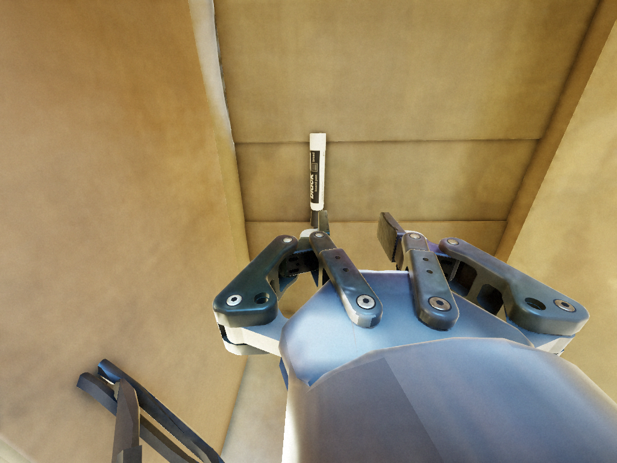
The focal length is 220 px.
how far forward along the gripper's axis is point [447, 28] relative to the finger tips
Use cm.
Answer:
13.2
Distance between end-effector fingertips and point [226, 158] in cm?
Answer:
16.2
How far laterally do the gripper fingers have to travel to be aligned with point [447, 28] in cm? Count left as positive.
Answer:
-10.0
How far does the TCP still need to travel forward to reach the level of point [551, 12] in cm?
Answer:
13.5
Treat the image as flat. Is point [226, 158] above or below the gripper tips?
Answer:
above
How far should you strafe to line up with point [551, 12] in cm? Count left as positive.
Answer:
-19.8
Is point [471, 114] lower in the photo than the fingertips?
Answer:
no
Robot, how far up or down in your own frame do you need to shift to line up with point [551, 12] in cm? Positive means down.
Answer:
-16.3
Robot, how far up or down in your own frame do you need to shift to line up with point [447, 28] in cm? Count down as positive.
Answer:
-15.1
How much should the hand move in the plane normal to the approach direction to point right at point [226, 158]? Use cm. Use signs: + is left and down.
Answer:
12.8, -3.2
